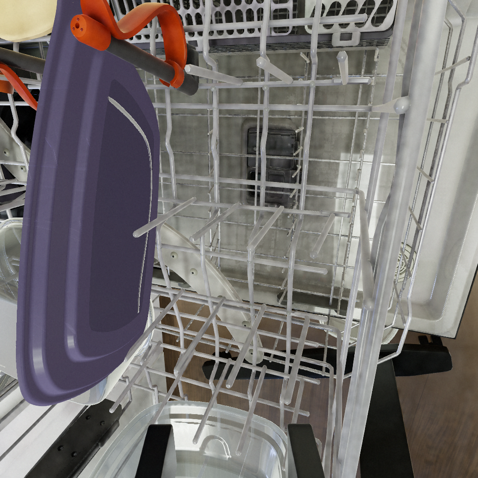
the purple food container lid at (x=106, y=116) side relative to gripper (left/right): Left
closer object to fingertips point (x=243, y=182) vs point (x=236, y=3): Point (x=243, y=182)
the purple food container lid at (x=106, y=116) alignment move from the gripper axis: 6.8 centimeters left; 9.7 centimeters up
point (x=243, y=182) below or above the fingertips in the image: Above
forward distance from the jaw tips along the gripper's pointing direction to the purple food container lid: 11.0 centimeters
